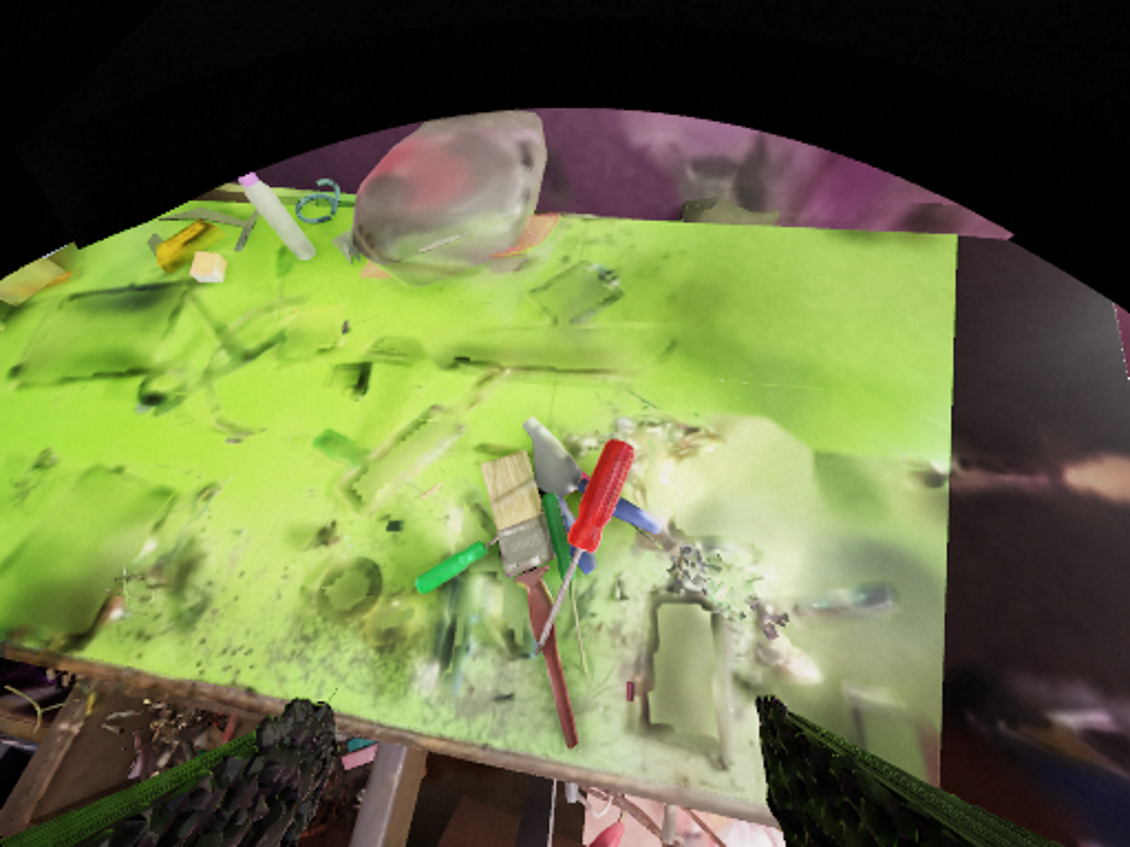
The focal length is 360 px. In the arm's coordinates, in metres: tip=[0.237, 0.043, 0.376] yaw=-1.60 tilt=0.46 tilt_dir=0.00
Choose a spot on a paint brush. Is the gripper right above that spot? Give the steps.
Paint brush: pixel (526, 521)
Spot straight below the gripper: (565, 625)
Error right in the picture ~ -0.038 m
Error up in the picture ~ 0.091 m
Picture right, in the arm's axes = (cos(yaw), sin(yaw)) = (cos(-1.60), sin(-1.60)) = (-0.029, -1.000)
Picture up, in the arm's axes = (-sin(yaw), cos(yaw)) = (1.000, -0.029)
Move = error right * picture right + error up * picture up = -0.038 * (-0.029, -1.000) + 0.091 * (1.000, -0.029) = (0.092, 0.035) m
New position = tip + move = (0.237, 0.043) + (0.092, 0.035) = (0.329, 0.078) m
Length of the move = sqrt(0.092**2 + 0.035**2) = 0.098 m
Lined up (within 0.02 m)? 0.098 >= 0.02, so no
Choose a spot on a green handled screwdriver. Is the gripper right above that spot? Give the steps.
Green handled screwdriver: pixel (451, 563)
Spot straight below the gripper: (565, 625)
Error right in the picture ~ -0.108 m
Error up in the picture ~ 0.053 m
Picture right, in the arm's axes = (cos(yaw), sin(yaw)) = (cos(-1.60), sin(-1.60)) = (-0.029, -1.000)
Picture up, in the arm's axes = (-sin(yaw), cos(yaw)) = (1.000, -0.029)
Move = error right * picture right + error up * picture up = -0.108 * (-0.029, -1.000) + 0.053 * (1.000, -0.029) = (0.056, 0.106) m
New position = tip + move = (0.237, 0.043) + (0.056, 0.106) = (0.293, 0.149) m
Length of the move = sqrt(0.056**2 + 0.106**2) = 0.120 m
Lined up (within 0.02 m)? 0.120 >= 0.02, so no
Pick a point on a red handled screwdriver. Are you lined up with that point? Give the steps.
Red handled screwdriver: pixel (616, 473)
Spot straight below the gripper: (565, 625)
Error right in the picture ~ 0.049 m
Error up in the picture ~ 0.128 m
Picture right, in the arm's axes = (cos(yaw), sin(yaw)) = (cos(-1.60), sin(-1.60)) = (-0.029, -1.000)
Picture up, in the arm's axes = (-sin(yaw), cos(yaw)) = (1.000, -0.029)
Move = error right * picture right + error up * picture up = 0.049 * (-0.029, -1.000) + 0.128 * (1.000, -0.029) = (0.127, -0.053) m
New position = tip + move = (0.237, 0.043) + (0.127, -0.053) = (0.364, -0.010) m
Length of the move = sqrt(0.127**2 + (-0.053)**2) = 0.138 m
Lined up (within 0.02 m)? 0.138 >= 0.02, so no
